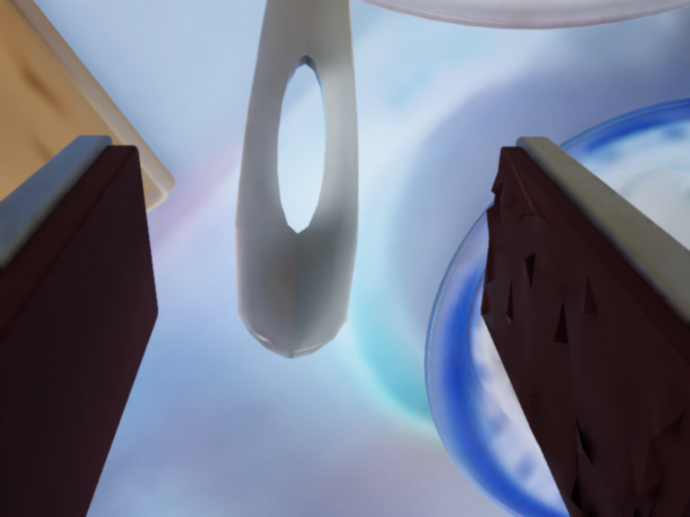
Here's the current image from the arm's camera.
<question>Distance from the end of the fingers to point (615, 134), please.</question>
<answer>Something like 17.0 cm.</answer>
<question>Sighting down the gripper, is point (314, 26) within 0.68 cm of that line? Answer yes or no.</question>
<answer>no</answer>
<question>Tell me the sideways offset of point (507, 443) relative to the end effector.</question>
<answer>My estimate is 7.7 cm right.</answer>
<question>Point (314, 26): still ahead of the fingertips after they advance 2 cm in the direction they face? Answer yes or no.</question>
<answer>yes</answer>
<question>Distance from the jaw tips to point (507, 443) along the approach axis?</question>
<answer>I'd say 13.7 cm.</answer>
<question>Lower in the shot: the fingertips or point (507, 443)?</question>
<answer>In the shot, point (507, 443) appears lower than the fingertips.</answer>
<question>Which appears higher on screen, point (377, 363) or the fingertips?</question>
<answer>The fingertips are higher in the picture.</answer>
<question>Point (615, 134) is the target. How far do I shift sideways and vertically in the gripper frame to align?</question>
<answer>Shift 9.7 cm right and 3.1 cm down.</answer>
